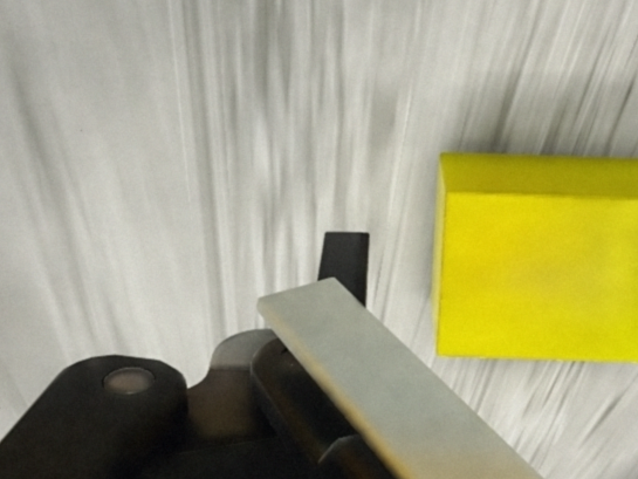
| the yellow block at (542, 246) ↔ the spot at (424, 292) distance | 0.033 m |
| lens-to-yellow block at (542, 246) distance | 0.175 m |
| farther from camera (the spot at (423, 454) vs the spot at (183, 212)) | the spot at (183, 212) |
| depth of the spot at (136, 233) | 0.200 m |
| range delta the spot at (74, 324) minus the spot at (473, 458) | 0.119 m |
